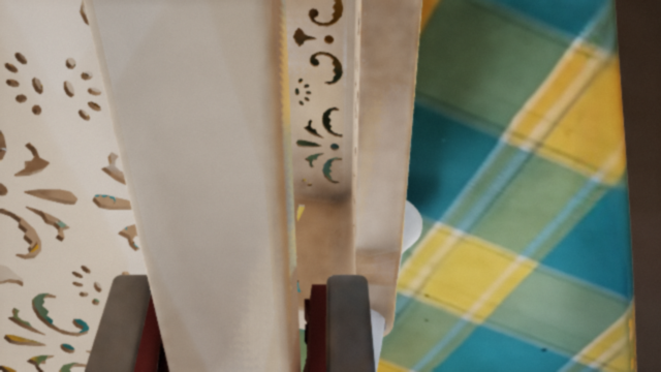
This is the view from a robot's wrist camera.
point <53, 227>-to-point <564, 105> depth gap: 13.9 cm
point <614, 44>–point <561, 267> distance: 10.5 cm
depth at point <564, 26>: 25.9 cm
